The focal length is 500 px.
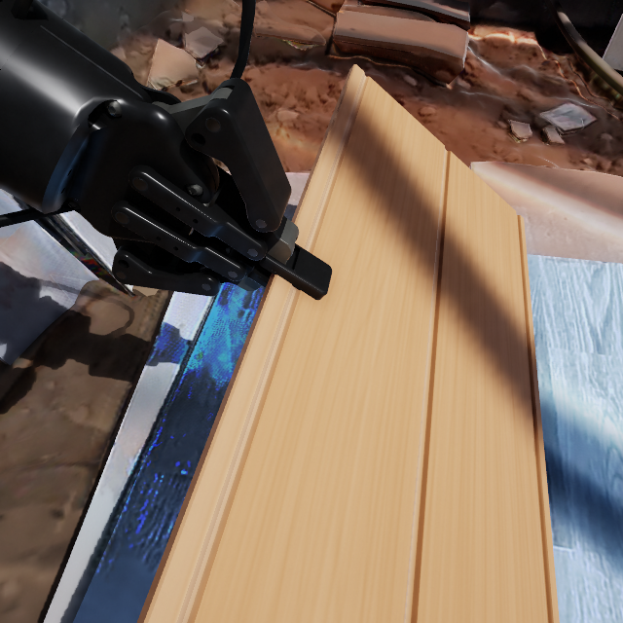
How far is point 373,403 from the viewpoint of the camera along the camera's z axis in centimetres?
24.9

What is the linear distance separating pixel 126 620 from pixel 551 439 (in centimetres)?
31.3

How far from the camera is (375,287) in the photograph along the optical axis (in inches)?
11.45

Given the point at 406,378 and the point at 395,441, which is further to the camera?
the point at 406,378

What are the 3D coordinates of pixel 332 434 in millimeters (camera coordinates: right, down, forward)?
(9, 56, 225)

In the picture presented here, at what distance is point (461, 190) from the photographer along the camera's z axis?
0.421 metres

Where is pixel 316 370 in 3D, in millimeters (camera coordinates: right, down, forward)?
(3, 28, 236)

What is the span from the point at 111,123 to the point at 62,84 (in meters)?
0.021

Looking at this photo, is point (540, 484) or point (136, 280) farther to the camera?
point (540, 484)

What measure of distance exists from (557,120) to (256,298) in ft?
2.112

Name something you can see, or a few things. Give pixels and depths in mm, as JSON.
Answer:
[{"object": "tile shard", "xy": [176, 67], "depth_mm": 922}, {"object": "small tile offcut", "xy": [568, 124], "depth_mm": 810}]

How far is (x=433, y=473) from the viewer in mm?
253

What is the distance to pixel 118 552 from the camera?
33.2 centimetres

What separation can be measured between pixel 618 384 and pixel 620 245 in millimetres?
191

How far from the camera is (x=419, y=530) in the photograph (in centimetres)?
23.3

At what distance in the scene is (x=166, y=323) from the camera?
47.3 centimetres

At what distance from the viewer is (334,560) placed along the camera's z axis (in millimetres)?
198

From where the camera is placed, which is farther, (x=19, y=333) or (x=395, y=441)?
(x=19, y=333)
